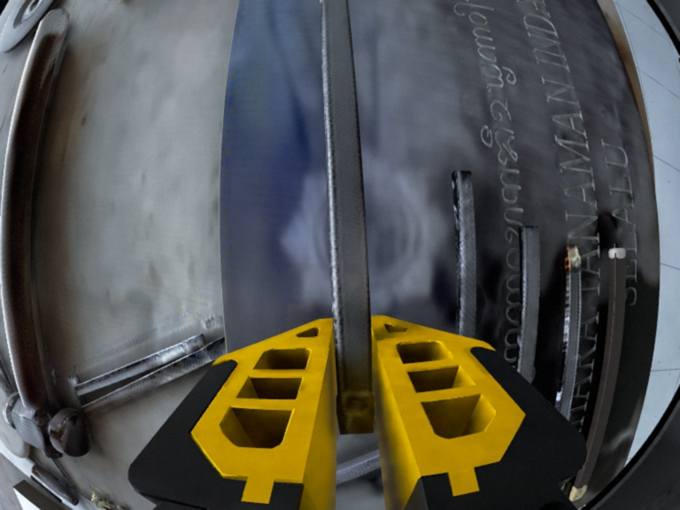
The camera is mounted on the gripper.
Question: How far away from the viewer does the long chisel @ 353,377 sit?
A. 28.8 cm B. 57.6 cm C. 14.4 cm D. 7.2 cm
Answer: D.

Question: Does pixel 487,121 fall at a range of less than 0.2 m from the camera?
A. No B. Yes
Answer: B.

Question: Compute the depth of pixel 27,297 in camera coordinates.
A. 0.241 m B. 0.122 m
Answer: B.

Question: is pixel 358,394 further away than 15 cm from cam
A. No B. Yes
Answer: A.

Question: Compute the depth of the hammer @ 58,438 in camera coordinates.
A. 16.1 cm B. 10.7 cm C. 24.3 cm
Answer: B.

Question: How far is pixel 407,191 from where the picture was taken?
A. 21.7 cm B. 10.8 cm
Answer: B.

